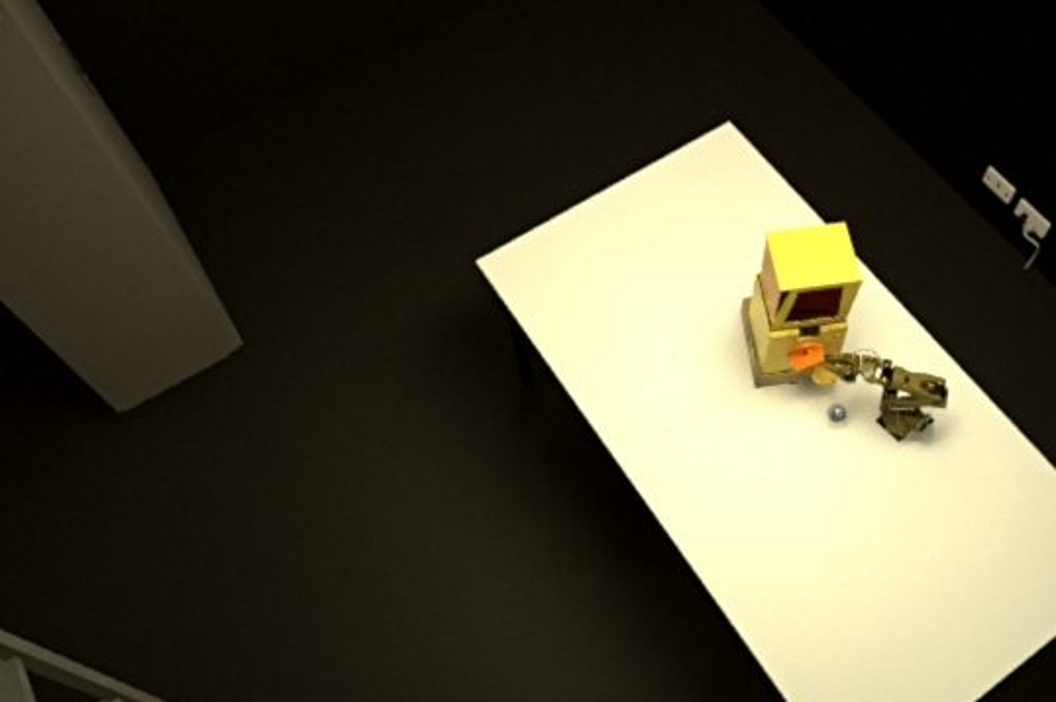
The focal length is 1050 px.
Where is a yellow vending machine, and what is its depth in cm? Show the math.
Position in the image: (788, 334)
Edges: (754, 289), (851, 307)
Span in the image = √((851 − 754)² + (307 − 289)²) = 99 px
True span ≈ 25.1 cm
Distance = focal length × true span / span in the image = 1050 × 25.1 / 99 = 266.2 cm
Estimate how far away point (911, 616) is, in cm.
244.0
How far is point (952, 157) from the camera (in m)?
3.901
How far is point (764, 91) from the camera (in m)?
4.260
